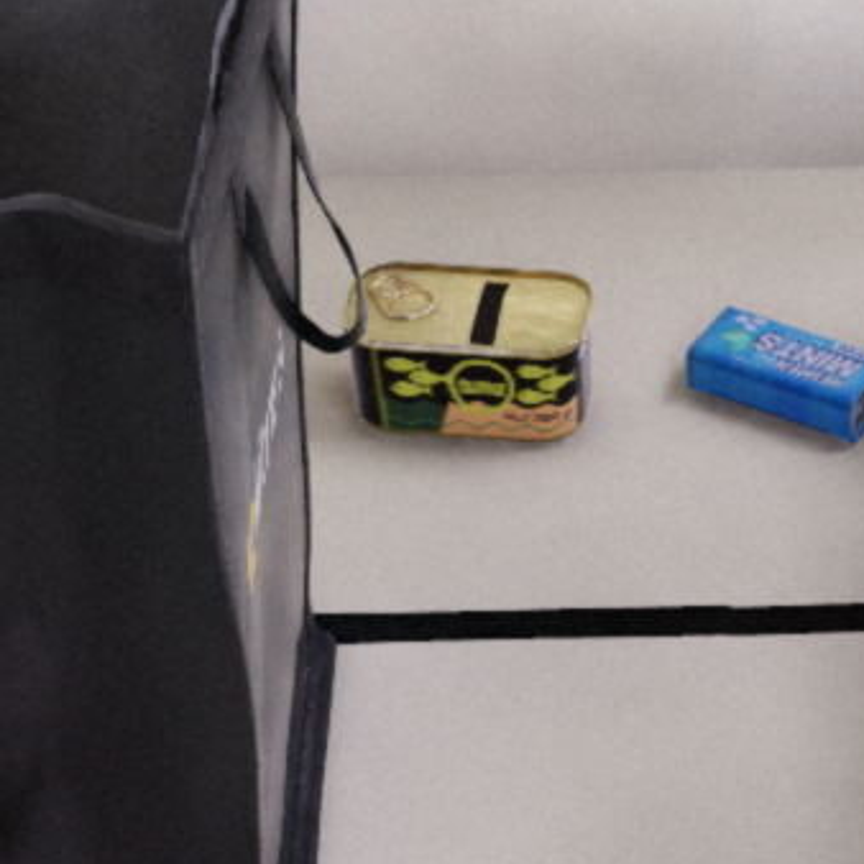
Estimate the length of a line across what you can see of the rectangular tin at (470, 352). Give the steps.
Actual size ≈ 7.2 cm
Edge pixels: (464, 439), (476, 266)
Size in pixels = √((476 - 464)² + (439 - 266)²) = 173 px
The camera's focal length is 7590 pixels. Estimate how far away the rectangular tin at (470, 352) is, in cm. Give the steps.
Depth = focal length × actual size / size in pixels = 7590 × 7.2 / 173 = 315.9 cm
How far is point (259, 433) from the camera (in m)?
2.729
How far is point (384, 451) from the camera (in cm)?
308.6
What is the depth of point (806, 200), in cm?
321.8
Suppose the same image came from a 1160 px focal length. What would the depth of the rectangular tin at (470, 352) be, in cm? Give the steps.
Depth = focal length × actual size / size in pixels = 1160 × 7.2 / 173 = 48.3 cm
